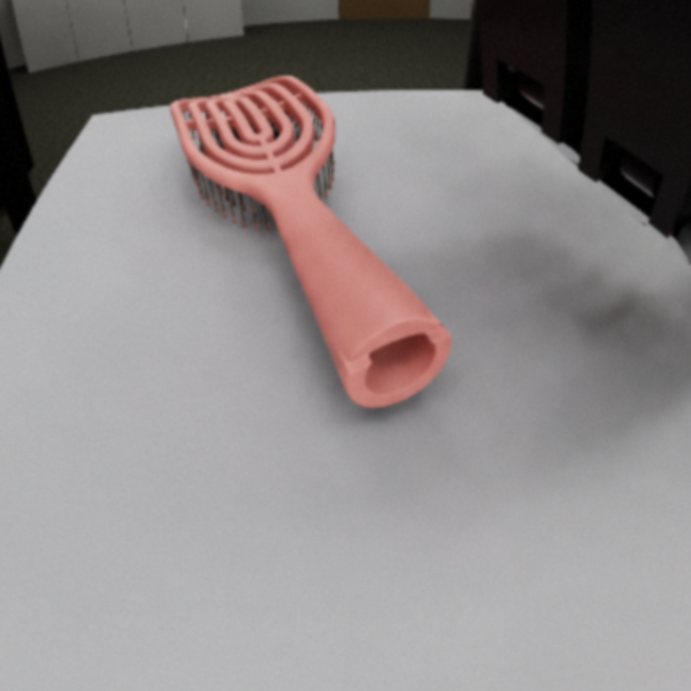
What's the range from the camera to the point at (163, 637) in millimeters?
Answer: 98
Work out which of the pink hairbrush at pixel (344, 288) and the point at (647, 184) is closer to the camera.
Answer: point at (647, 184)
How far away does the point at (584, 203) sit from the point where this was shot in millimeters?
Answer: 234
